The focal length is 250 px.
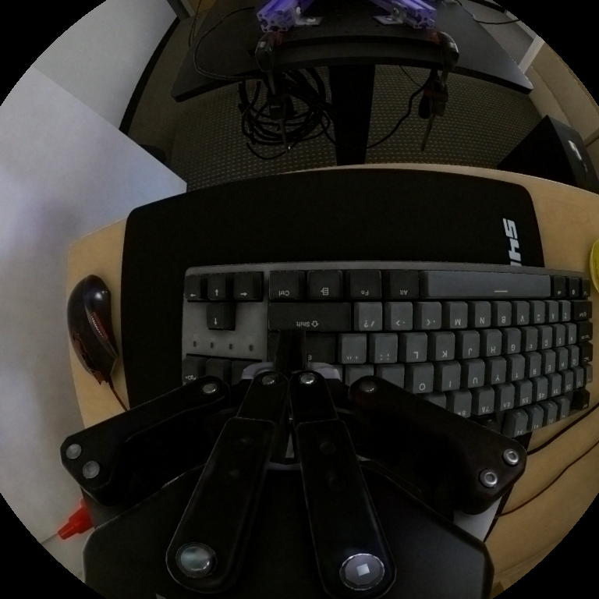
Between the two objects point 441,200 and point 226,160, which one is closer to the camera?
point 441,200

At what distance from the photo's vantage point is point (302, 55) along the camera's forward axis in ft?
0.705

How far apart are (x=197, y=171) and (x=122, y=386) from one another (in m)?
1.170

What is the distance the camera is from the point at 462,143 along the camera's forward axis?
2.780 feet

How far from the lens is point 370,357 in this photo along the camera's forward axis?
140 millimetres

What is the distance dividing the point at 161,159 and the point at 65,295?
39.53 inches

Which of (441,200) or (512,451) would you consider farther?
(441,200)

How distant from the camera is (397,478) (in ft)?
0.505

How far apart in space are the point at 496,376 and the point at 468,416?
0.106ft

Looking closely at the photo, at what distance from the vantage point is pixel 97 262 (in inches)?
8.43

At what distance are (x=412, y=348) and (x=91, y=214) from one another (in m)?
0.839

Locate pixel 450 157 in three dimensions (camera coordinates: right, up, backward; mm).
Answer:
(703, 659, -859)

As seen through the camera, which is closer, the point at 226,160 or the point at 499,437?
the point at 499,437

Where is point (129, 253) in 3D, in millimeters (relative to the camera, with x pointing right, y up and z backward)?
(-168, 46, -201)

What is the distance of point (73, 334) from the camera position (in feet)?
0.567

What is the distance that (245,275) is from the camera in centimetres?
15.0

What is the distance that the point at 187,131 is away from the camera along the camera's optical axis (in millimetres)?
1085
